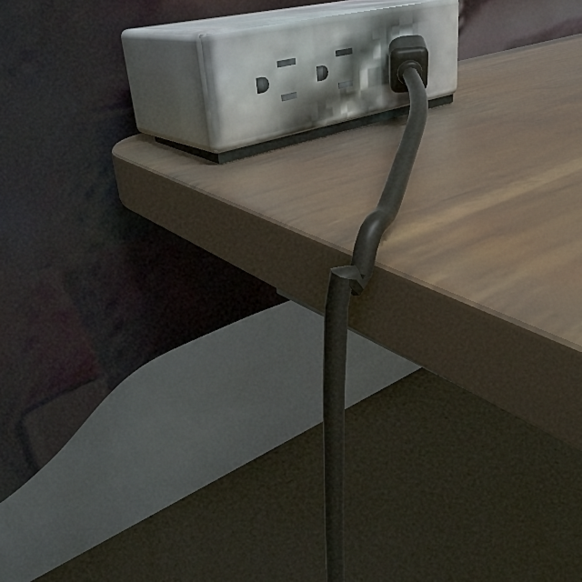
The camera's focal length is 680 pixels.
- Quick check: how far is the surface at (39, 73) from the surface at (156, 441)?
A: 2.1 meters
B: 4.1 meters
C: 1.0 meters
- C
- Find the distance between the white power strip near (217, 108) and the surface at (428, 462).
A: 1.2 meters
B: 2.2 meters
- A
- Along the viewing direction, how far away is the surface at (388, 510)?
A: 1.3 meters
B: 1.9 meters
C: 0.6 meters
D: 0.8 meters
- A
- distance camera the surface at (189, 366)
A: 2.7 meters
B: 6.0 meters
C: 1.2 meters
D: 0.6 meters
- C
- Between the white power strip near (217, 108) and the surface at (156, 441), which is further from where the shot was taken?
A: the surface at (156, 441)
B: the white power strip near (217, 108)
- A
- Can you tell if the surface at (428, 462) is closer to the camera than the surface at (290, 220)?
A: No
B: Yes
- A
